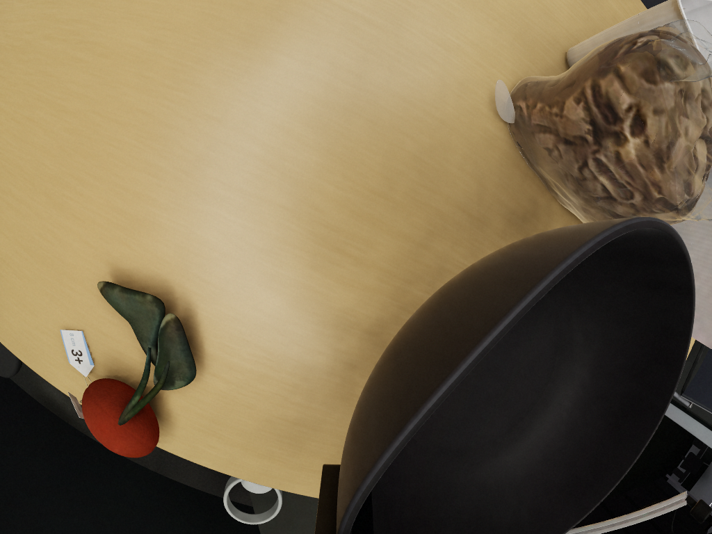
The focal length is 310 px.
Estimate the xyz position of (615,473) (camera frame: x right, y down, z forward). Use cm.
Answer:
(14.3, 11.4, 10.1)

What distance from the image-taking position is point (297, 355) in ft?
0.834

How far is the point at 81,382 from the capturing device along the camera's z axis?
22.5cm

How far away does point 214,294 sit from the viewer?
0.231 m

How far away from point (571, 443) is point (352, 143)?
0.832 ft

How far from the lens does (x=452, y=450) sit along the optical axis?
139 mm

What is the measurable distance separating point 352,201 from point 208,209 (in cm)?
11.2

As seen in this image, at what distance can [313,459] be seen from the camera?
0.287 meters

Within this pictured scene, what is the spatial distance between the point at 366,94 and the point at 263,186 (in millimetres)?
106

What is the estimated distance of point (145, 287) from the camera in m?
0.219

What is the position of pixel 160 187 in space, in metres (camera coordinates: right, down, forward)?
(-0.153, -0.062, 0.204)

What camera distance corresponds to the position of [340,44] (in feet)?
0.655

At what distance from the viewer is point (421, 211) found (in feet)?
0.794

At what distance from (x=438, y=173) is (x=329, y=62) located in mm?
124

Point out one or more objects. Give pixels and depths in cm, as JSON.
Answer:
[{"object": "black bowl", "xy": [504, 379], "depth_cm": 13.5}, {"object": "controller", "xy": [259, 518], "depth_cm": 35.5}, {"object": "red plush vegetable", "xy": [117, 426], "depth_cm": 18.2}]

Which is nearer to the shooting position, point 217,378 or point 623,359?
point 623,359

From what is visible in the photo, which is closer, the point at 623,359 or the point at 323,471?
the point at 323,471

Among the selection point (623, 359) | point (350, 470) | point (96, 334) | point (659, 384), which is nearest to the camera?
point (350, 470)
